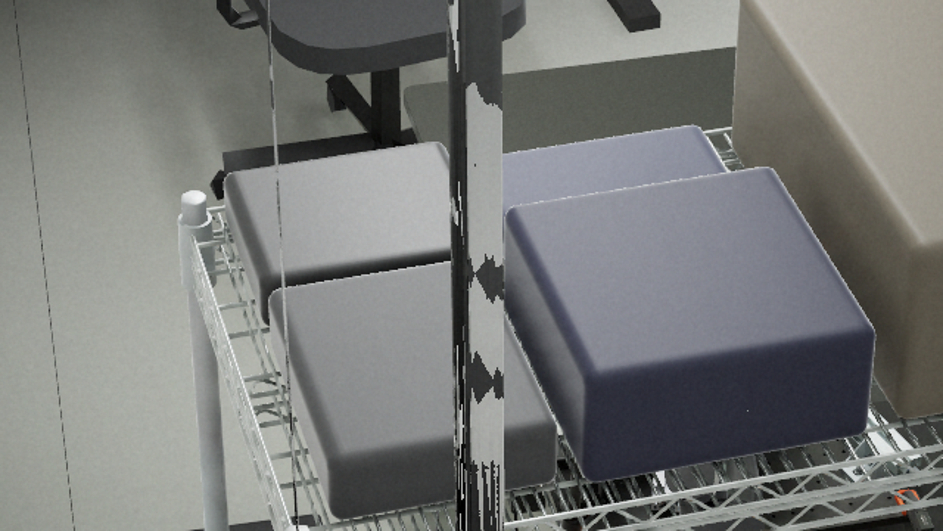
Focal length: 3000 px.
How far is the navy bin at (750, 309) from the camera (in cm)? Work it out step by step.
Real span ~ 29.6 cm
Edge pixels: (524, 349), (849, 291)
Span in the image = sqrt((849 - 524)**2 + (349 - 291)**2) = 330 px
Depth = focal length * real span / span in the image = 3000 * 29.6 / 330 = 269.1 cm
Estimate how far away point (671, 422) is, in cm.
254.5
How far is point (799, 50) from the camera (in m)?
2.781
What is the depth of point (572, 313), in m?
2.569
